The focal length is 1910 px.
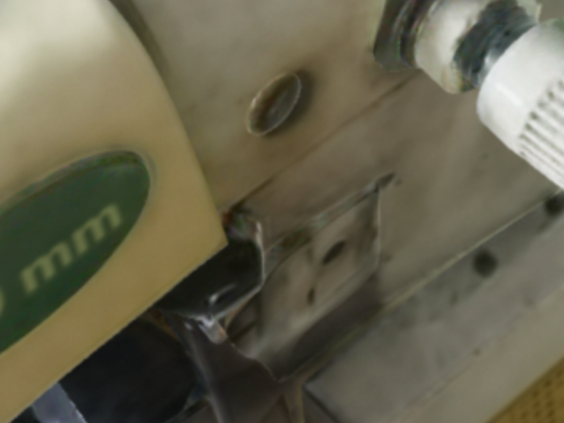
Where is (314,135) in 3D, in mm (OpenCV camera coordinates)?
(5, -12, 291)

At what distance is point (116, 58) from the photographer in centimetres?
24.4

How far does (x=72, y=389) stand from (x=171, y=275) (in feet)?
0.167

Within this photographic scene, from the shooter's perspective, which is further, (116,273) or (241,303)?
(241,303)

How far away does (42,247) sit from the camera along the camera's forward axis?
24.5 cm

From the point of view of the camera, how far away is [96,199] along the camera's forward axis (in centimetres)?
24.8

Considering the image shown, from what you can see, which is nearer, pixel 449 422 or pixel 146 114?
pixel 146 114

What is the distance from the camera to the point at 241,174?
0.283 metres

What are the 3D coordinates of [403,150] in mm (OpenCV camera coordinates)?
(20, -10, 315)

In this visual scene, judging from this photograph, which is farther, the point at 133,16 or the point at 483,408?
the point at 483,408

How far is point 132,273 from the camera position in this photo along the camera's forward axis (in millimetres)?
260

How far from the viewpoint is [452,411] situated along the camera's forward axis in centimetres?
34.7

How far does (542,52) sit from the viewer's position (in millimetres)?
271

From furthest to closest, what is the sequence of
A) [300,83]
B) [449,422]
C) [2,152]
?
1. [449,422]
2. [300,83]
3. [2,152]

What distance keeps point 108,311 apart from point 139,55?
37 mm

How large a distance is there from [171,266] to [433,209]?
3.38 inches

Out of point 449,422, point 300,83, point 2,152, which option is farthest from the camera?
point 449,422

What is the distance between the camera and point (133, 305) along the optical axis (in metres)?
0.263

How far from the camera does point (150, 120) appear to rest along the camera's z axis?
0.251 metres

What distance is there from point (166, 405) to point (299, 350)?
26 mm

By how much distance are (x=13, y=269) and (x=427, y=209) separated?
11.1 cm

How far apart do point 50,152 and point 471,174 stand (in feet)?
0.376

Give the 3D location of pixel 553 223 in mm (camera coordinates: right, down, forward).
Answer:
(51, 2, 358)
